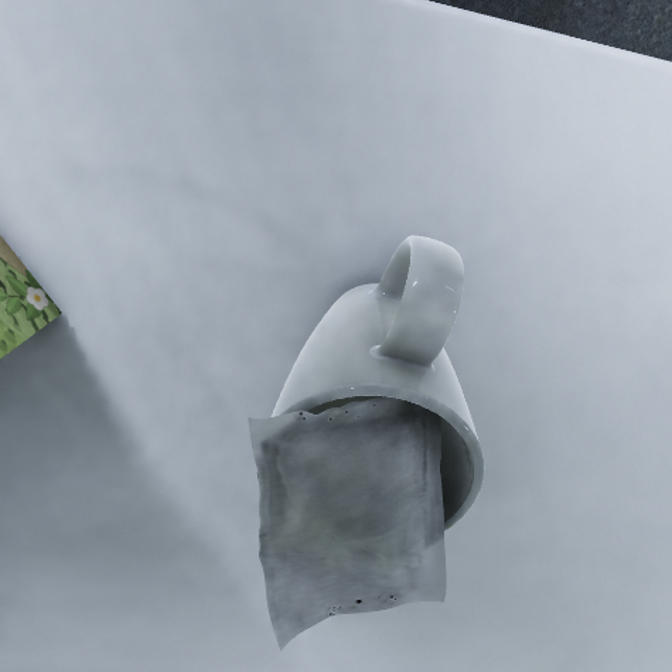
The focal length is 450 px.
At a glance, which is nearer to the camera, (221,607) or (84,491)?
(84,491)

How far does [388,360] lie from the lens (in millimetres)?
137

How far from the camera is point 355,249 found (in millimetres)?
213

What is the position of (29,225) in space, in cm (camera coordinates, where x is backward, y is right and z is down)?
(-22.4, -13.7, -5.0)

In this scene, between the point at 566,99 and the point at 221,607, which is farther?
the point at 221,607

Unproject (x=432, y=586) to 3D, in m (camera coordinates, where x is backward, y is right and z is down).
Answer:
(-0.149, 0.034, 0.085)

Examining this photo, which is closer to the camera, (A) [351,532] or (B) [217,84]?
(A) [351,532]

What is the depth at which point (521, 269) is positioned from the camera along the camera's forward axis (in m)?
0.21

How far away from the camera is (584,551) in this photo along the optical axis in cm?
30.2

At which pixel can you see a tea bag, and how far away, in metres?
[326,507], 0.133 metres

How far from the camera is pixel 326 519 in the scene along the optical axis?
0.14 metres

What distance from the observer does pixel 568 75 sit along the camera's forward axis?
0.17m

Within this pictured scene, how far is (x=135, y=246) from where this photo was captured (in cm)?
22.4

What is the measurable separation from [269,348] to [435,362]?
0.12 meters

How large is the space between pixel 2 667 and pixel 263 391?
41.3 centimetres

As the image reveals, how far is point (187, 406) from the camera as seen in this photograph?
0.27m

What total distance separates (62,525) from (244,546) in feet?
0.40

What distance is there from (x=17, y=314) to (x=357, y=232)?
15.7cm
